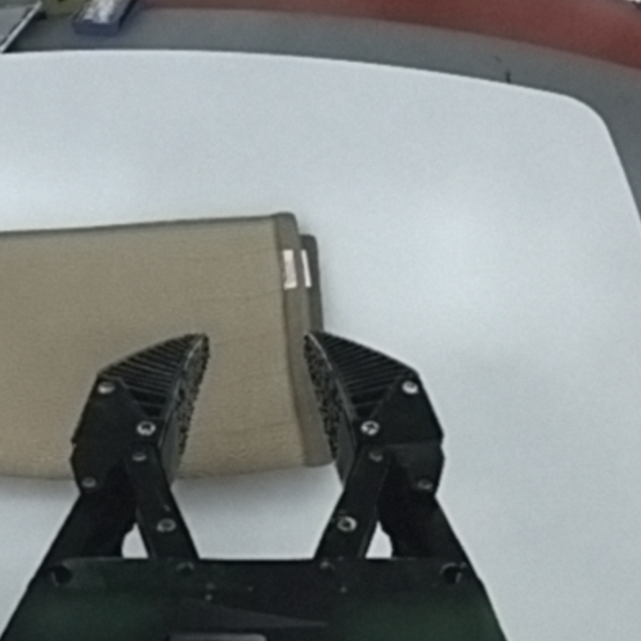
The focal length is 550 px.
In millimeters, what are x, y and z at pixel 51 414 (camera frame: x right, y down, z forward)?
(-147, 54, 275)

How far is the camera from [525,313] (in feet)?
1.121

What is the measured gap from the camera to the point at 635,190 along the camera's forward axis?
60.58 inches

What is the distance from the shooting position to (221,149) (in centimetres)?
38.9

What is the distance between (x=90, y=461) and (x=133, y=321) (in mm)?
192

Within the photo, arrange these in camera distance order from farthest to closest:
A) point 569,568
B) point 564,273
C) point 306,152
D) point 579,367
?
point 306,152, point 564,273, point 579,367, point 569,568

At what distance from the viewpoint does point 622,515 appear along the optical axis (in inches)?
11.07

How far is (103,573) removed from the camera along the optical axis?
83mm

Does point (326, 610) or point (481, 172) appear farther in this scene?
point (481, 172)

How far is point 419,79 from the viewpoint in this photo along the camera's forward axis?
44.9 centimetres

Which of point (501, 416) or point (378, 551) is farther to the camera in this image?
point (501, 416)

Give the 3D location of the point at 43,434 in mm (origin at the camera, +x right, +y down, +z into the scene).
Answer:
(-148, 64, 266)

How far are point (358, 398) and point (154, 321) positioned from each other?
182mm

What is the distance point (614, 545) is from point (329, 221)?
275mm

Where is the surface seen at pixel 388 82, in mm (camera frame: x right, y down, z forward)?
(62, -204, 443)

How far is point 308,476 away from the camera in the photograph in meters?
0.283

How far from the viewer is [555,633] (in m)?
0.248

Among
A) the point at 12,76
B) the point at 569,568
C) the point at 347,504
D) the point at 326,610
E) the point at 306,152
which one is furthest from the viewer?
the point at 12,76

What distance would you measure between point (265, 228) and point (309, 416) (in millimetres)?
133

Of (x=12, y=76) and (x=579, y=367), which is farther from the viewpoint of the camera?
(x=12, y=76)

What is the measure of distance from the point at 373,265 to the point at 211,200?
120 millimetres

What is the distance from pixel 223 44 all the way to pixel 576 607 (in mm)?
1941

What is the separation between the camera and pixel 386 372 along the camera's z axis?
0.177m
